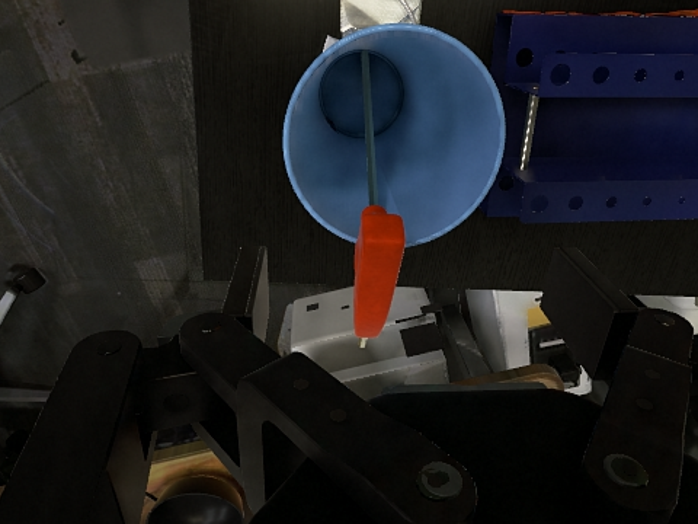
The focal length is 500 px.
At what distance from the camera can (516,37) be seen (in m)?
0.28

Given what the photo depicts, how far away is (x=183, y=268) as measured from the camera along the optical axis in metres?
1.42

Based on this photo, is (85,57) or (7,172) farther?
(7,172)

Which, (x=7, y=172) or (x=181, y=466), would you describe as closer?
(x=181, y=466)

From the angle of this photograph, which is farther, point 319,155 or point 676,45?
point 676,45

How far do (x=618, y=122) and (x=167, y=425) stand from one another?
348 millimetres

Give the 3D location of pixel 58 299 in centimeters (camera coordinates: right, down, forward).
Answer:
(-81.2, 10.4, 143.4)

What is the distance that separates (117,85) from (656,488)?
134.8 centimetres

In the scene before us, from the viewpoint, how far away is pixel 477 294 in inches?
51.43

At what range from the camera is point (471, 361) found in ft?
4.11

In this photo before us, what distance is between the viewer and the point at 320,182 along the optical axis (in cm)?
23.9

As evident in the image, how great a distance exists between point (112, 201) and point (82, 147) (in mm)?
147

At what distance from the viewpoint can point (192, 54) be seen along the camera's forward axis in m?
0.30

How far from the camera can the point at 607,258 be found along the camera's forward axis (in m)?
0.39

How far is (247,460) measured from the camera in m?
0.09

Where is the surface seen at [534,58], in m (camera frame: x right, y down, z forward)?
(0.109, -0.119, 0.288)

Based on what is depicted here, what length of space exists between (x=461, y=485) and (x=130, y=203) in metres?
1.40
